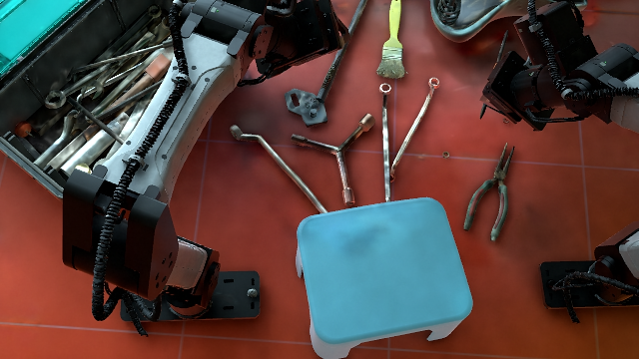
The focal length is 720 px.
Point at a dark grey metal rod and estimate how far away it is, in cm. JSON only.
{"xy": [316, 115], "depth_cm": 118.3}
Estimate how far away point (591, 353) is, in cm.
106.8
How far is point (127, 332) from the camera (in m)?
1.06
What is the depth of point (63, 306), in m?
1.07
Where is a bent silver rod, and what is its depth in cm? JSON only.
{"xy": [314, 199], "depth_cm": 112.2}
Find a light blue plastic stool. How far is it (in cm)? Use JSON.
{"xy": [344, 257], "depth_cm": 96.9}
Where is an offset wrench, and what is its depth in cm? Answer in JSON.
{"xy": [384, 136], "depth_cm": 117.4}
